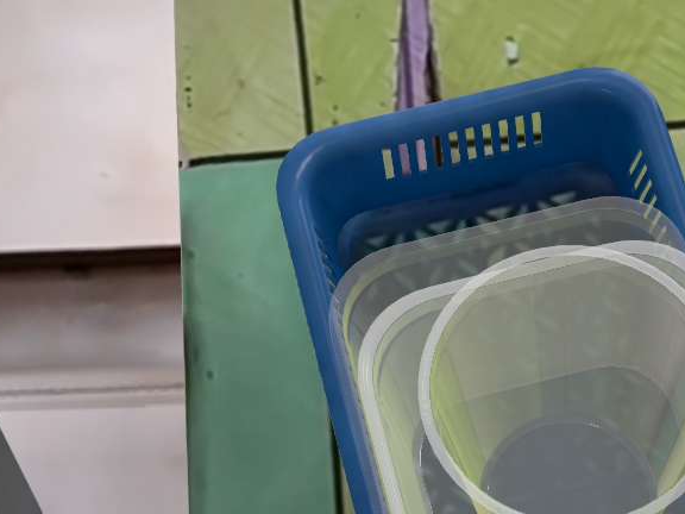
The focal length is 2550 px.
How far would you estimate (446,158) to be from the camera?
1.07 metres

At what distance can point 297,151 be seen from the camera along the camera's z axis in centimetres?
104.5

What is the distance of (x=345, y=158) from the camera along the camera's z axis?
1052mm

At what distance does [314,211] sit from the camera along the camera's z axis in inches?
41.34

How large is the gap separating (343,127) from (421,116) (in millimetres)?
33

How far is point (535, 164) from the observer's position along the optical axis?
3.546 ft

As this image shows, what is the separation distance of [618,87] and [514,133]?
48 mm

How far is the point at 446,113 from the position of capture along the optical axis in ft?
3.44

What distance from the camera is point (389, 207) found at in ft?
3.55

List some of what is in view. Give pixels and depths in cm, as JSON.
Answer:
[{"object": "clear round cup", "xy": [585, 371], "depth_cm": 98.4}, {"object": "blue plastic basket", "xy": [577, 156], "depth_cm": 108.2}]

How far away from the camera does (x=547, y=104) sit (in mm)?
1052

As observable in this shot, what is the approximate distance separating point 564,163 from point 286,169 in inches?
4.91

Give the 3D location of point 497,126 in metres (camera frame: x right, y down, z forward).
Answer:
(0.064, -0.054, 1.057)

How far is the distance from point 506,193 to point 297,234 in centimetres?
10.3

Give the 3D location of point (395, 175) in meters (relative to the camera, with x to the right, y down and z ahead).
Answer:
(0.022, -0.034, 1.067)
